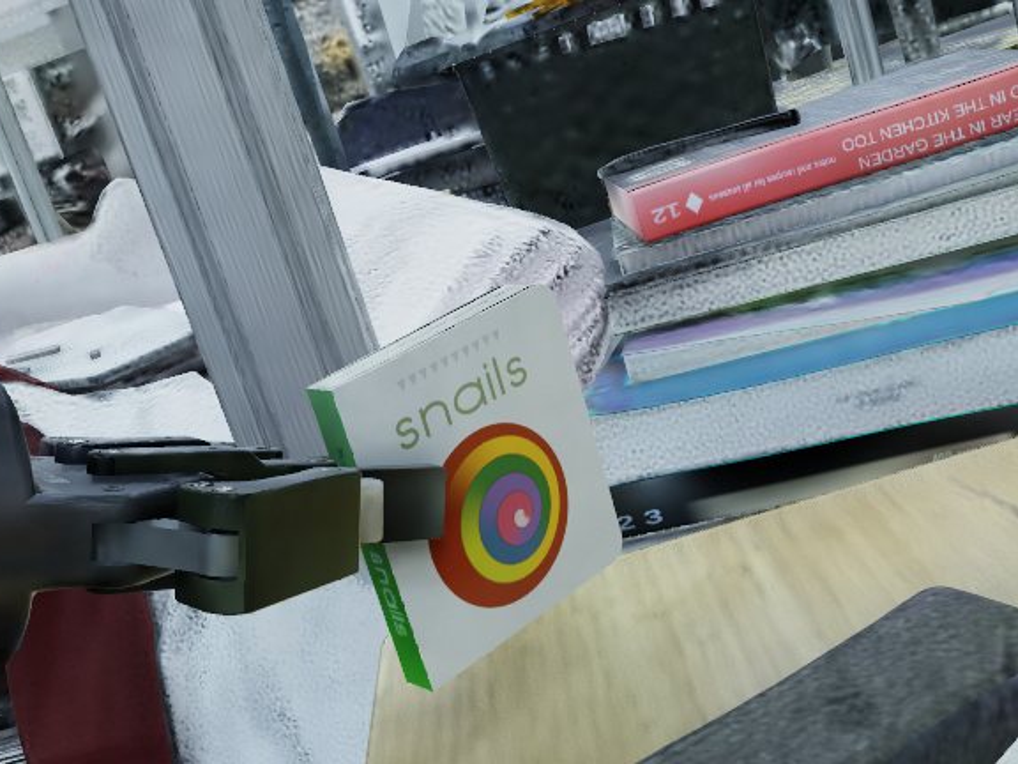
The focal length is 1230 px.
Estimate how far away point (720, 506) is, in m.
0.627
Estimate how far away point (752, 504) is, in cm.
62.3
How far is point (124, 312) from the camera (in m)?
1.020
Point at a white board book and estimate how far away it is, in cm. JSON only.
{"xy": [524, 435], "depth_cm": 39.0}
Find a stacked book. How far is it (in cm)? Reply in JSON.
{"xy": [1006, 335], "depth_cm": 53.7}
